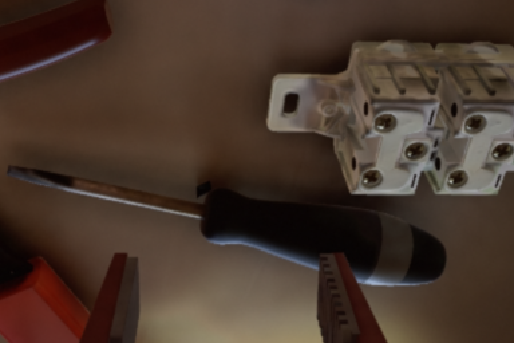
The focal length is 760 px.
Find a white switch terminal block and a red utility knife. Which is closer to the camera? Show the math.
White switch terminal block: pixel (457, 131), depth ≈ 21.1 cm
Red utility knife: pixel (52, 336), depth ≈ 26.4 cm
Comparison: 21.1 < 26.4
Closer to the camera: white switch terminal block
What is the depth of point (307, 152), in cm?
24.6
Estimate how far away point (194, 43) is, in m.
0.220
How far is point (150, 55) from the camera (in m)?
0.221
